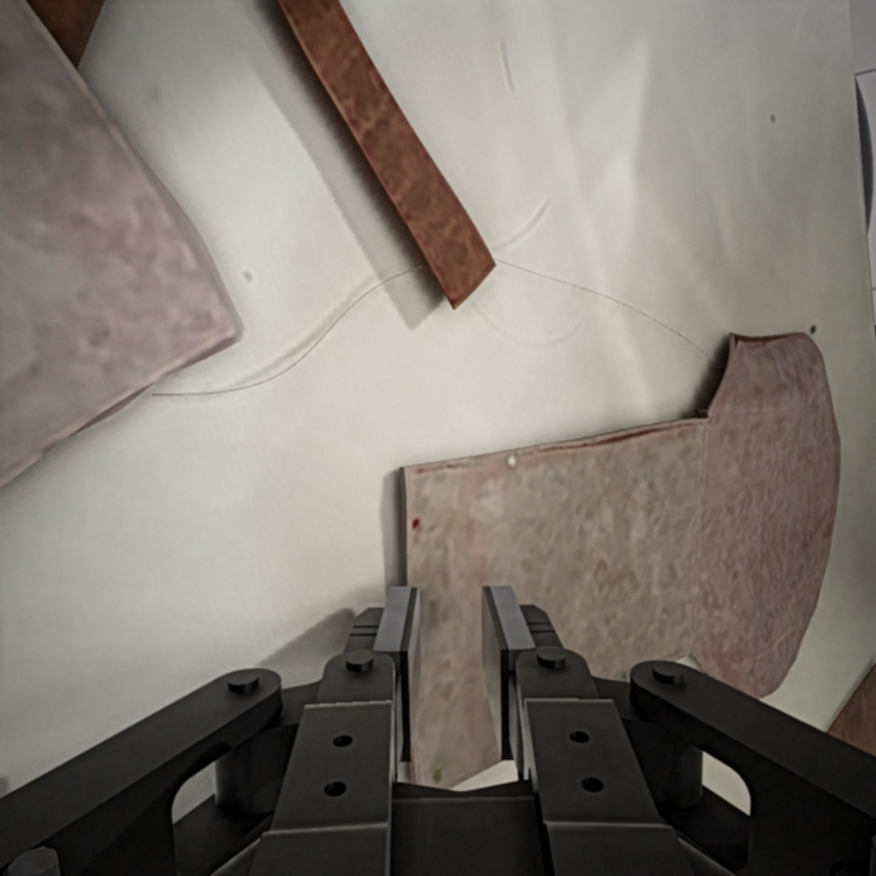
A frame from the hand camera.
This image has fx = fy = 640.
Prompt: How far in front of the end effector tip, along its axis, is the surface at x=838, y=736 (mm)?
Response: 159 mm forward.

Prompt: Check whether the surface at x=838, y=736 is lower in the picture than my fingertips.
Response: Yes.

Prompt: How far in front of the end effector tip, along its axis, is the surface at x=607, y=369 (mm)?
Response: 61 mm forward.

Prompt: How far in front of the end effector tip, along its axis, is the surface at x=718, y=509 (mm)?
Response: 88 mm forward.

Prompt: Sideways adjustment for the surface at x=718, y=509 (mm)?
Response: 100 mm to the right to line up with the surface at x=718, y=509.

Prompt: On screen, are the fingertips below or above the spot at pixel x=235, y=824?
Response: In the image, the fingertips are above the spot at pixel x=235, y=824.

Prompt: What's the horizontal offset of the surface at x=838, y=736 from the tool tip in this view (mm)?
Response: For the surface at x=838, y=736: 198 mm to the right.

